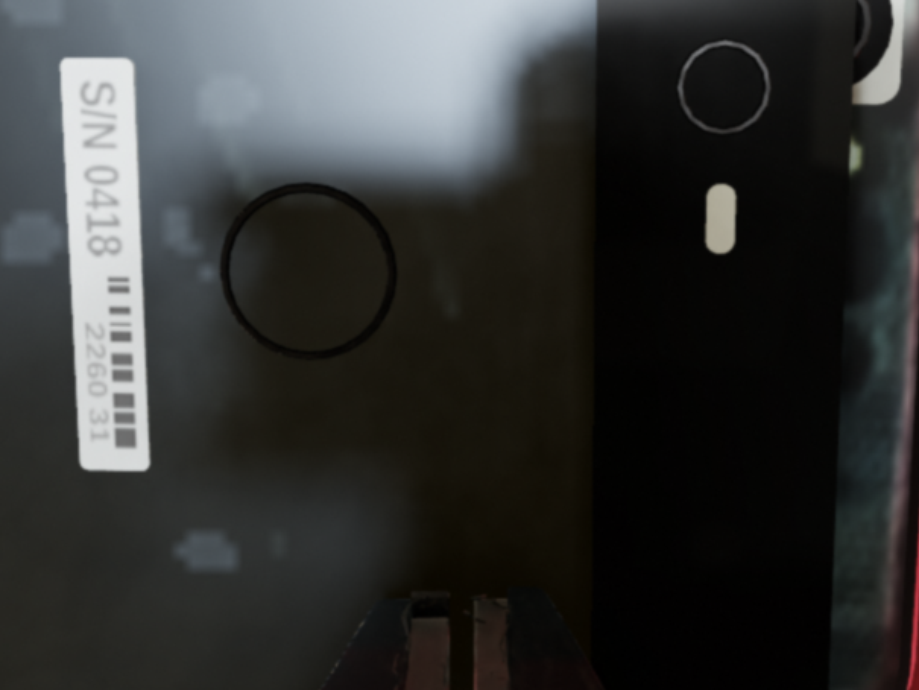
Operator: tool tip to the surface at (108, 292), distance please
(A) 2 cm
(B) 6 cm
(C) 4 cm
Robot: C
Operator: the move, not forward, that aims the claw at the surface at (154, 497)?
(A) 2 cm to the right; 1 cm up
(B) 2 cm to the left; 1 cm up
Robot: B
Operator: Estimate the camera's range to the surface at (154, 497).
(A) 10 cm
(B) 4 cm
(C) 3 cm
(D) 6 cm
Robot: A
